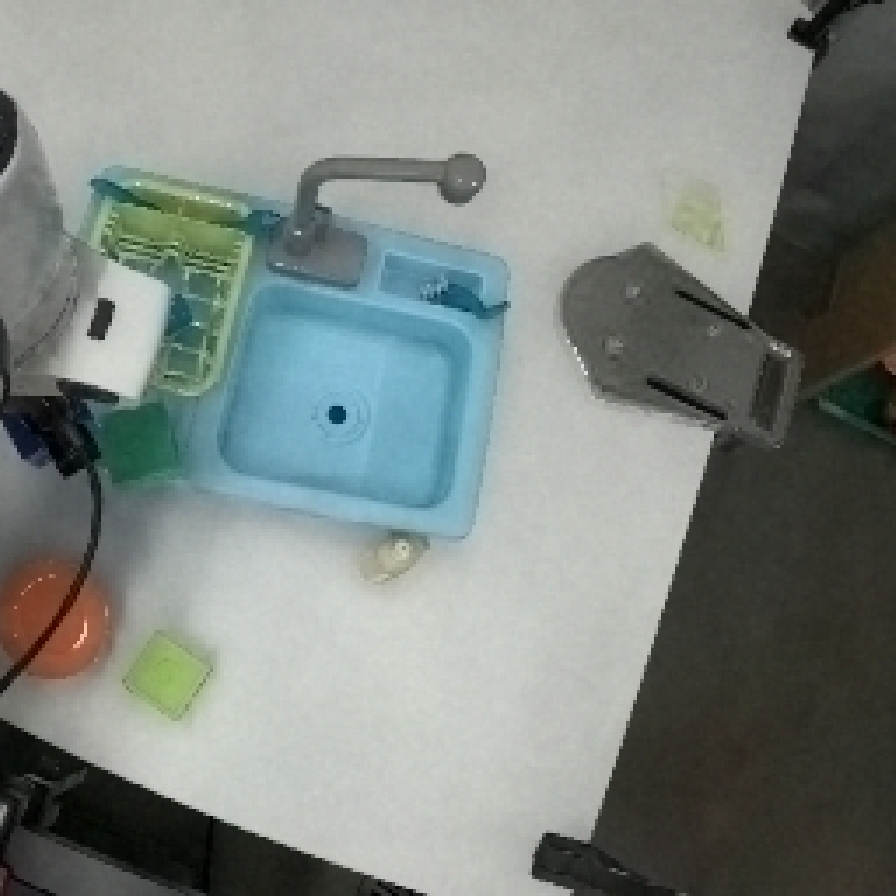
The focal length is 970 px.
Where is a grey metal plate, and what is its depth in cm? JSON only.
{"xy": [642, 320], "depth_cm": 100.7}
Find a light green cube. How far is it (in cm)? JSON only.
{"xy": [155, 677], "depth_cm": 70.7}
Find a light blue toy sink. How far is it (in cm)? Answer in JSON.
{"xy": [337, 435], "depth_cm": 84.1}
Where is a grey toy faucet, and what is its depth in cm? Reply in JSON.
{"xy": [337, 253], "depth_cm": 81.1}
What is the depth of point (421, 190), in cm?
98.5
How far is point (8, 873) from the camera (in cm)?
54.7
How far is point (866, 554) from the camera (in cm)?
182.7
